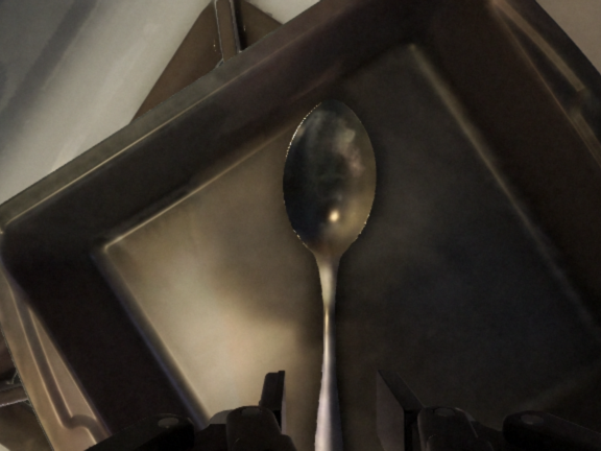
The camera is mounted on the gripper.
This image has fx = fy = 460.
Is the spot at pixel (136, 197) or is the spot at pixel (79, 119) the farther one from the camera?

the spot at pixel (79, 119)

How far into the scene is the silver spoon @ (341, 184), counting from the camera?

20.3 cm

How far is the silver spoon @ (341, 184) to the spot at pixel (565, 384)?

13.8 cm

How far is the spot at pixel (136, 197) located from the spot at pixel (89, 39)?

9.5 cm

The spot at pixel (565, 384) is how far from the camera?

21.5 cm

